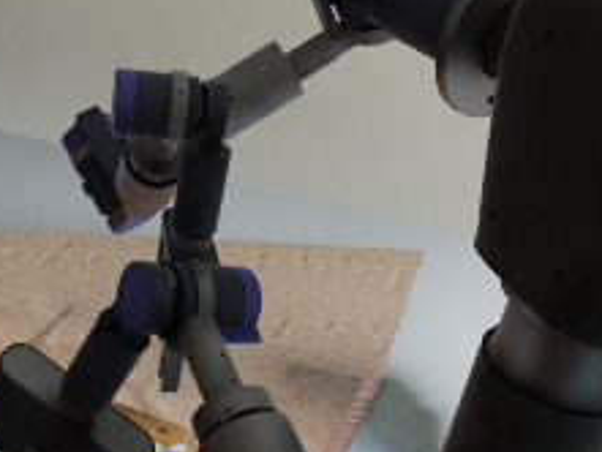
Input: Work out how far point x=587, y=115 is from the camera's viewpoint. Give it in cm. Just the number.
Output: 77.0
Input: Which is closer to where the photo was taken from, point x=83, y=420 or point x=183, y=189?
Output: point x=83, y=420
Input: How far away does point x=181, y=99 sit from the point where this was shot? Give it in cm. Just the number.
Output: 81.7
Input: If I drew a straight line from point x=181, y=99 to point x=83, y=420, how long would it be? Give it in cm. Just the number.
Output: 29.6
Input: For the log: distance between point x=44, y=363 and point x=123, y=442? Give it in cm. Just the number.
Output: 10.0
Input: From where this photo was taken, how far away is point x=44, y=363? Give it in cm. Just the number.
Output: 77.3
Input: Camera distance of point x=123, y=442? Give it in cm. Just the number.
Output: 75.7
